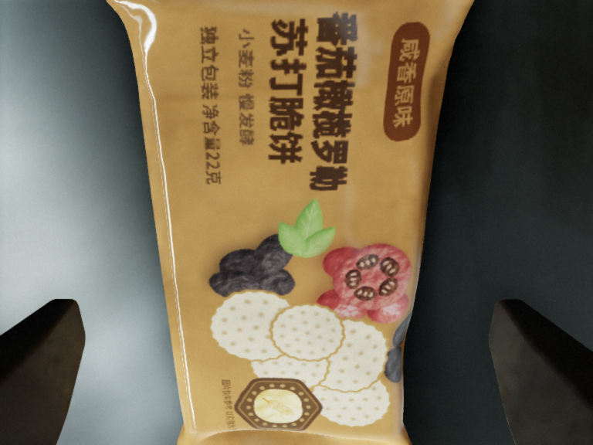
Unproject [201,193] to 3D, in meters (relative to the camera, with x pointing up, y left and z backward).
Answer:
(0.005, 0.017, -0.106)

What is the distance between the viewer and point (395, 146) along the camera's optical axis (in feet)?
0.339

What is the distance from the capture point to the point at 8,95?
115mm

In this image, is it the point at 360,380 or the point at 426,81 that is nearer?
the point at 426,81

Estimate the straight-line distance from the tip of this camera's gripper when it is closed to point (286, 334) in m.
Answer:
0.014

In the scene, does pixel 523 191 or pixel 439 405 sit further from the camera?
pixel 439 405

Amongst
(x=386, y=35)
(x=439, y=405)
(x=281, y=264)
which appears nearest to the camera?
(x=386, y=35)

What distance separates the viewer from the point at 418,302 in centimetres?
14.1

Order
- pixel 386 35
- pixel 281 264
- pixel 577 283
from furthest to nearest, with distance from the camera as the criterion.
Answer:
1. pixel 577 283
2. pixel 281 264
3. pixel 386 35

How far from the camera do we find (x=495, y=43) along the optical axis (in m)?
0.109

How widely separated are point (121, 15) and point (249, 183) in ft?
0.112

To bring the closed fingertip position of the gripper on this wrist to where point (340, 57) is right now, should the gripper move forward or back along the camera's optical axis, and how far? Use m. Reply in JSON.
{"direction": "back", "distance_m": 0.017}

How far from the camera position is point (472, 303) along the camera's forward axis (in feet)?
0.462

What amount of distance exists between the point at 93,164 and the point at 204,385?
5.4cm

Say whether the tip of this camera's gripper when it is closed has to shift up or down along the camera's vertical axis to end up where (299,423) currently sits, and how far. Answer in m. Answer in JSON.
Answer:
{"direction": "down", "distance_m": 0.029}

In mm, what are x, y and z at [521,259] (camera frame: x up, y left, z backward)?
(-8, -51, -134)

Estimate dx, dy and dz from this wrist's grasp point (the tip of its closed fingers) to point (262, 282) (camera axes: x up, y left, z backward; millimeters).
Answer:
(7, 5, -6)

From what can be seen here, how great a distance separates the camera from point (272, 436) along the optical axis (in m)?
0.152

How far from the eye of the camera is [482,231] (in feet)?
0.428

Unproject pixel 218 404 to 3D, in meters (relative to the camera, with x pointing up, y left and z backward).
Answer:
(-0.042, 0.018, -0.135)

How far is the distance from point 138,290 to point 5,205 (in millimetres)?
35

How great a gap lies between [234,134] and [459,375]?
93 mm

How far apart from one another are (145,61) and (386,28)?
0.039 meters

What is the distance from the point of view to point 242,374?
13.1 cm

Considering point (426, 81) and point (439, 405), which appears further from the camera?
point (439, 405)

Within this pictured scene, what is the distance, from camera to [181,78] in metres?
0.095
